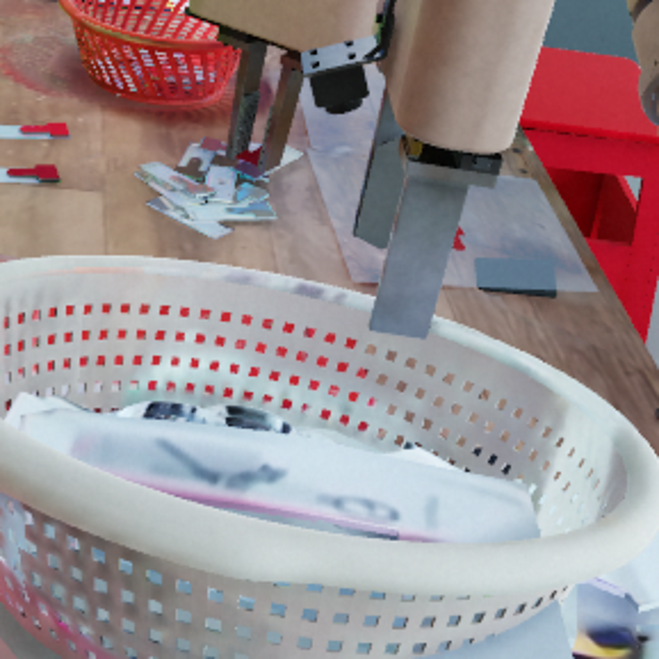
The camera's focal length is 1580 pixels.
If I drew a straight line from the large white perforated basket at pixel <99, 523> to the spot at <502, 552>, how long would it be?
141 millimetres
please estimate depth for the large white perforated basket at pixel <99, 523>
538 millimetres
Tell me by how much the spot at <594, 224> is farther from the camera than the spot at <279, 393>.
1651 millimetres
Depth to the spot at <502, 552>, please.
565 millimetres
am i right that the spot at <505, 532> is further from camera than the spot at <21, 53>
Reply YES or NO.
NO
how far away is the spot at <505, 532> from the spot at <434, 58>
200 millimetres
For this image, determine the depth of the spot at <434, 58>.
609 millimetres
